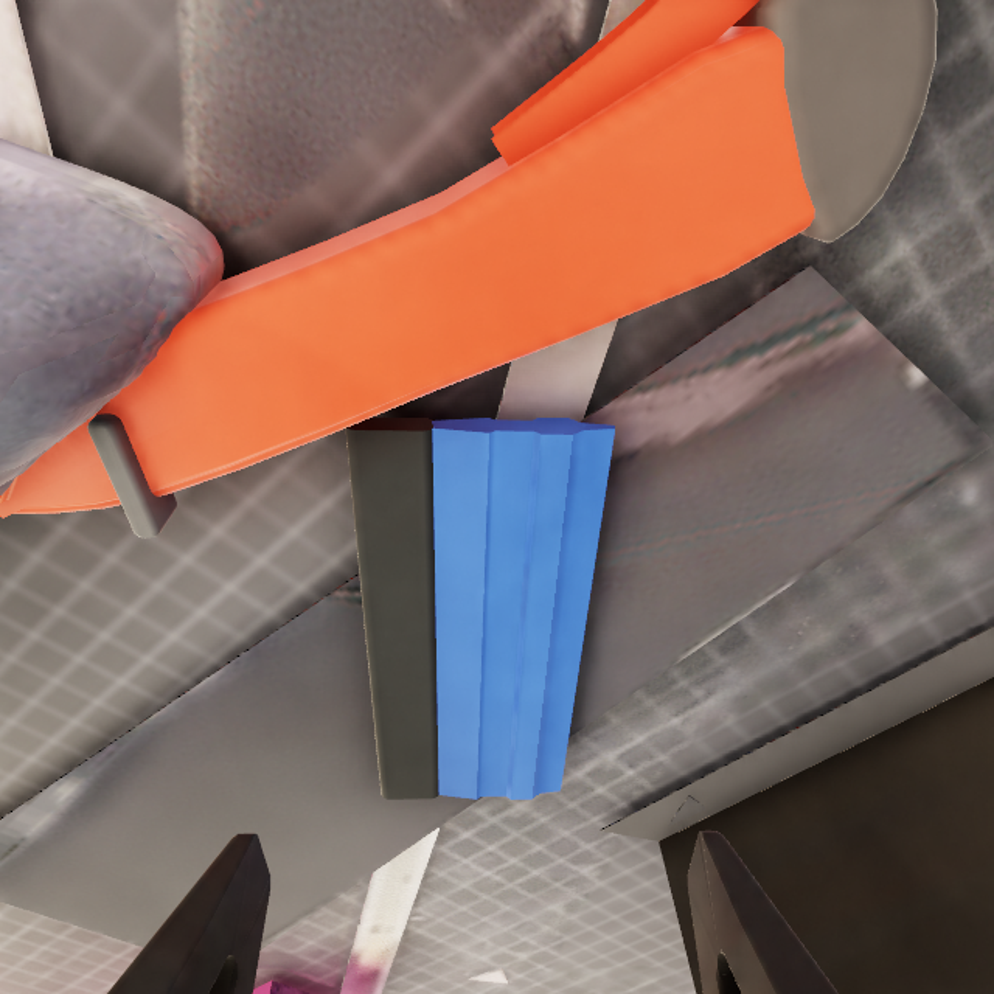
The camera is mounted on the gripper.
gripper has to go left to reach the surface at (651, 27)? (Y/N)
N
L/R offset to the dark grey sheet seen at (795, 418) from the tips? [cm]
5.2 right
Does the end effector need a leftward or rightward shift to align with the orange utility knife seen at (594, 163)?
right
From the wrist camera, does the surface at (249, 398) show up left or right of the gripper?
left
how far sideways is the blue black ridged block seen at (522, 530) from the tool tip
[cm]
0.7 right
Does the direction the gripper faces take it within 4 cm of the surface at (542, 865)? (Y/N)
N
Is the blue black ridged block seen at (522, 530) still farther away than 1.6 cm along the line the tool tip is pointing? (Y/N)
Y
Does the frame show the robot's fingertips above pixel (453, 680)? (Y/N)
N
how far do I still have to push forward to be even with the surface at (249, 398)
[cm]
2.4
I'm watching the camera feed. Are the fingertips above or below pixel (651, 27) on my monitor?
below
